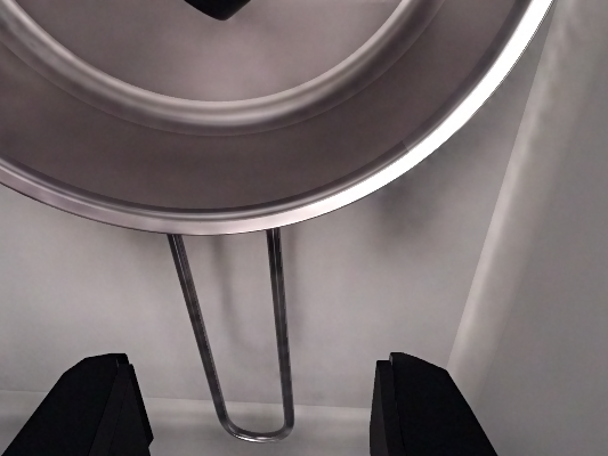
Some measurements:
From the lens, pixel <416, 82> is about 91 mm away.
From the lens, pixel <282, 322> is about 112 mm away.
From the lens, pixel <340, 153> is about 94 mm away.
From the lens, pixel <70, 59> is about 106 mm away.
